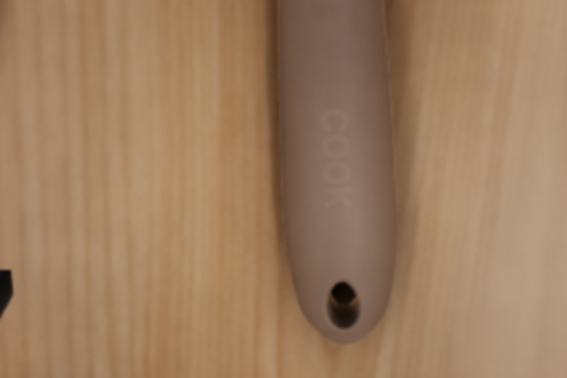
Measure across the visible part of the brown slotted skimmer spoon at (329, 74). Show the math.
Physical size ≈ 2.2 cm
Edge pixels: (279, 76), (388, 72)
Size in pixels = √((388 − 279)² + (76 − 72)²) = 109 px
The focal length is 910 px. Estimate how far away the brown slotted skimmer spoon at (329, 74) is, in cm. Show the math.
Distance from the camera = focal length × physical size ÷ size in pixels = 910 × 2.2 ÷ 109 = 18.4 cm
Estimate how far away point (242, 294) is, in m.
0.213
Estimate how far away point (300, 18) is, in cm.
17.9
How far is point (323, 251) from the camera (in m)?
0.191
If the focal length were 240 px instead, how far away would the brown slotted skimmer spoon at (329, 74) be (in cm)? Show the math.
Distance from the camera = focal length × physical size ÷ size in pixels = 240 × 2.2 ÷ 109 = 4.8 cm
